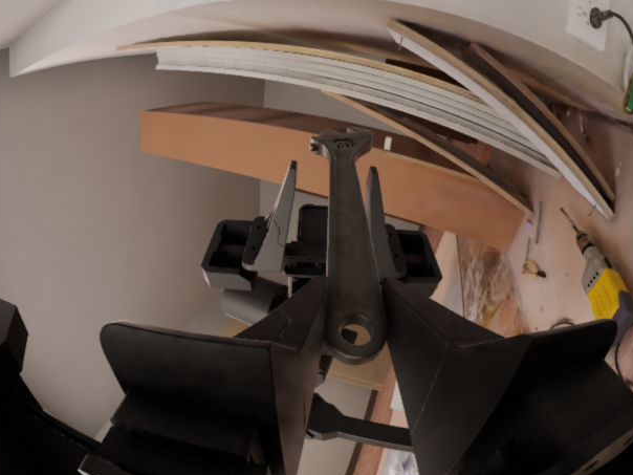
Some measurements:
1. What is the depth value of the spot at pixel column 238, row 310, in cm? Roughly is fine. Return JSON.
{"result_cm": 29}
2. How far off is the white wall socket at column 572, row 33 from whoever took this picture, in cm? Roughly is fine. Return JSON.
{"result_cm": 21}
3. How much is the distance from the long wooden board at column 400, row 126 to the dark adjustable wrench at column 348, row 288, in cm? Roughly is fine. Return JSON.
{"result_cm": 95}
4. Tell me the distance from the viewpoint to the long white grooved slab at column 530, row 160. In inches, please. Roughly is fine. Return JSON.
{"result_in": 28}
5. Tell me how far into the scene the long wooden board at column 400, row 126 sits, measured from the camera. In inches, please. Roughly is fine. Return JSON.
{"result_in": 36}
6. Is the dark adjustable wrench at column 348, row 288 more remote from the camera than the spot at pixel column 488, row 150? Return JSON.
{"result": false}
